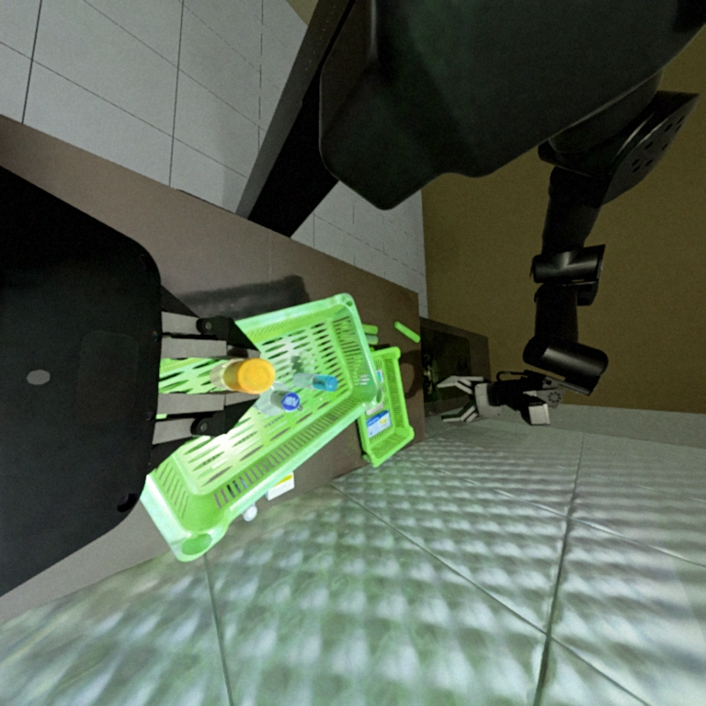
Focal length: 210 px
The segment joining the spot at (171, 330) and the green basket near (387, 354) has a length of 61 cm.
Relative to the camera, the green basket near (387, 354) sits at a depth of 67 cm.
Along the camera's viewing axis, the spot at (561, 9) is 16 cm out.
